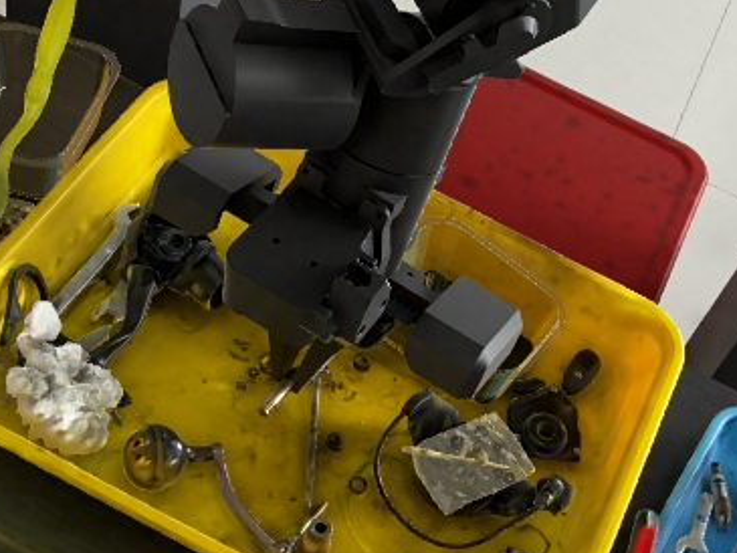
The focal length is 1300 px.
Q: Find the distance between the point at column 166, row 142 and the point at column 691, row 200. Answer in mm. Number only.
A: 526
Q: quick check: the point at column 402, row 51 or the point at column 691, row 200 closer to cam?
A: point at column 402, row 51
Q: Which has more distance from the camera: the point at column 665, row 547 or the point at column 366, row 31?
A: point at column 665, row 547
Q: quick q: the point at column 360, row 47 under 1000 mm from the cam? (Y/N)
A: Y.
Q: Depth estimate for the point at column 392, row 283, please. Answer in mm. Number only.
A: 628
